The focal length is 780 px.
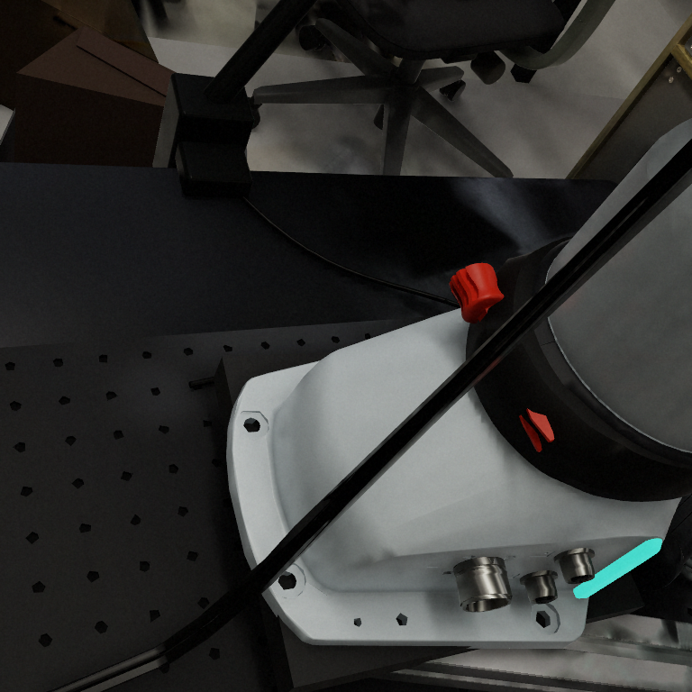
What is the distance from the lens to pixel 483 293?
31.9 cm

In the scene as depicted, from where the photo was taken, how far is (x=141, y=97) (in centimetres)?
97.8

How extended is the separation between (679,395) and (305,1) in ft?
1.343

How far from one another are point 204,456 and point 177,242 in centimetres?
17.0

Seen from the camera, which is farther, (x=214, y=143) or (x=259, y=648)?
(x=214, y=143)

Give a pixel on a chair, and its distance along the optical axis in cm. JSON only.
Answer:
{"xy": [407, 83], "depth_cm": 171.2}

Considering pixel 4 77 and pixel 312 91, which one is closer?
pixel 4 77

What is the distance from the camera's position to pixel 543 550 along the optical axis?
342 mm

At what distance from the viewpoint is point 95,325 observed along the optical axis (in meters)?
0.480

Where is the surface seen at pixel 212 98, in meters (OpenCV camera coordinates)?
(-0.097, -0.179, 0.564)

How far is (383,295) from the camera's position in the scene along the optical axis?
57.9 cm

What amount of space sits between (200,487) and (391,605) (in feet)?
0.422

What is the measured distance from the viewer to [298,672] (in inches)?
13.36

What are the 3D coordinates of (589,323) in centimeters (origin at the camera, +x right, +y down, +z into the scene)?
(9.1, -0.9, 29.2)

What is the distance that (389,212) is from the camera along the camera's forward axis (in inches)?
24.98

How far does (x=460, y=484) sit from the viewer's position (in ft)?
1.055

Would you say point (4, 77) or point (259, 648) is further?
point (4, 77)

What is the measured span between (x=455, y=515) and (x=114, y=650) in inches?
7.00
